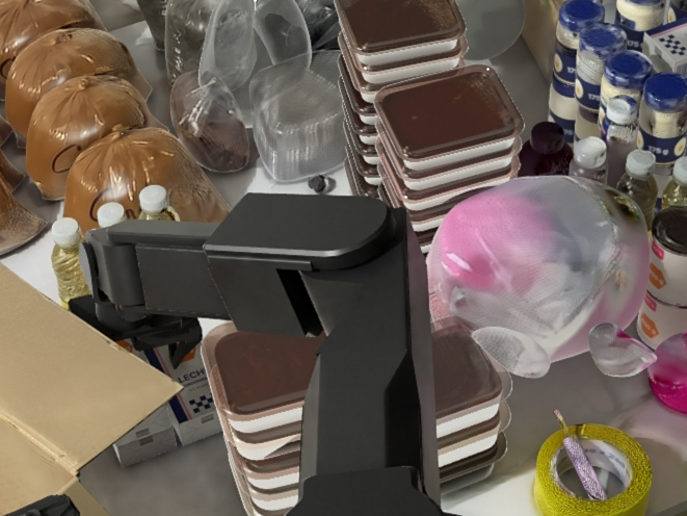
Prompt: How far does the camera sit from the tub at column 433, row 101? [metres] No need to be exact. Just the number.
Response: 1.7

